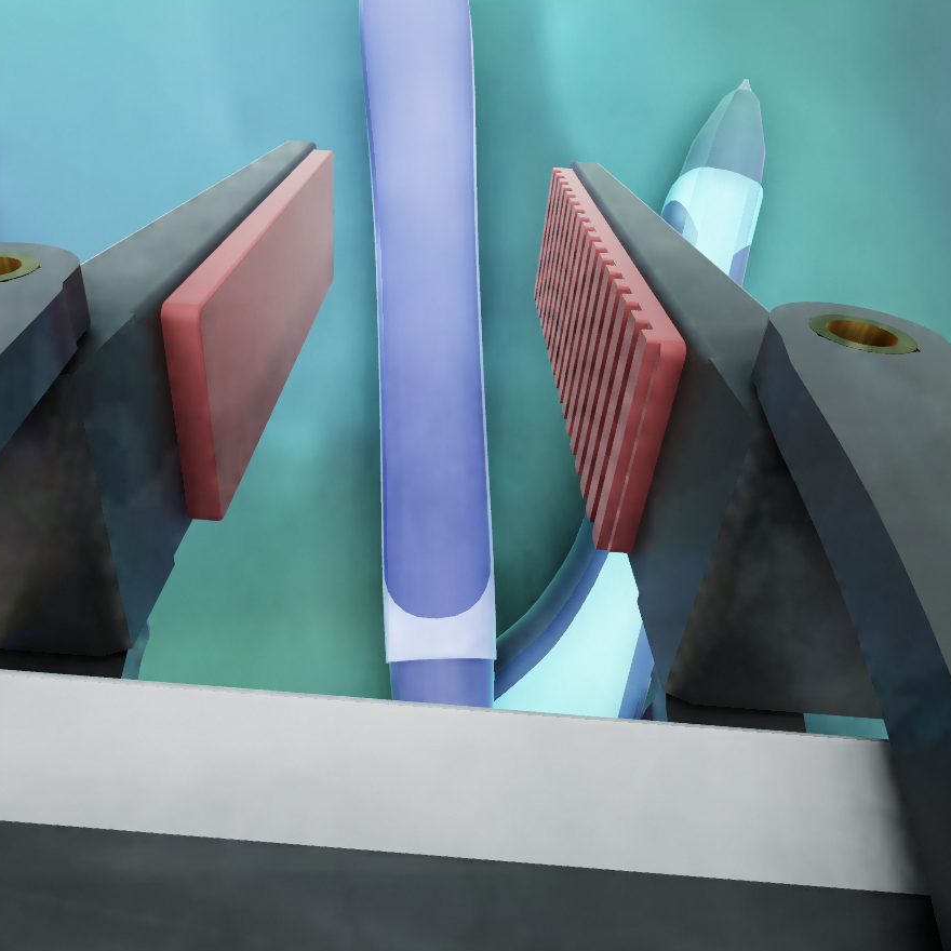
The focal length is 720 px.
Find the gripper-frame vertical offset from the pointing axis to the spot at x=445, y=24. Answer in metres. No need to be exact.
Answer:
0.03 m up.
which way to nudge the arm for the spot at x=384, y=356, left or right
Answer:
Left.
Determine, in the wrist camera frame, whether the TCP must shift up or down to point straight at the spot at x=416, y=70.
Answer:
Up.
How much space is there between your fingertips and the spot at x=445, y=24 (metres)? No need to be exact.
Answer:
0.05 m.
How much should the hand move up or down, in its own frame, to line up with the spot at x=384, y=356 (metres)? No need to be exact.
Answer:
0.03 m down.
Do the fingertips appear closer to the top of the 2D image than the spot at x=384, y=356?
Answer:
Yes.
